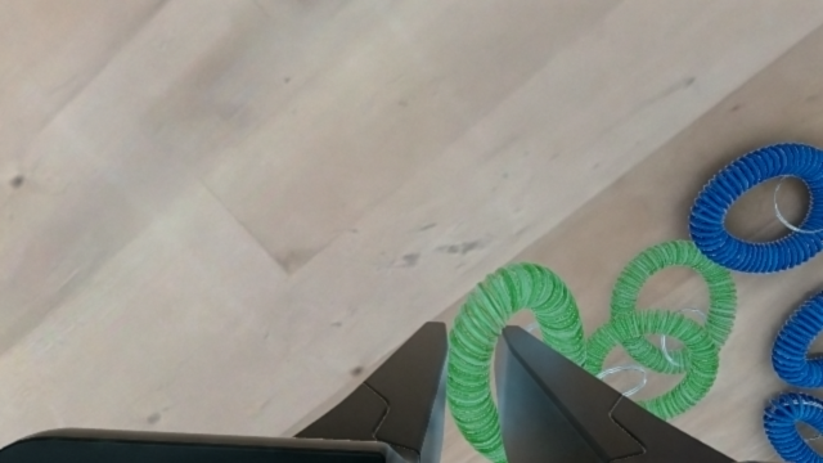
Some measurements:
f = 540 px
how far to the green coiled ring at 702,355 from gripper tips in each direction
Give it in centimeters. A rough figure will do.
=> right 9, down 4 and forward 7
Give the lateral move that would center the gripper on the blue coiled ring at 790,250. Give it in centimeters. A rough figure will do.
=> right 11
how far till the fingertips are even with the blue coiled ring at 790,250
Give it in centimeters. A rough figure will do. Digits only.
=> 8
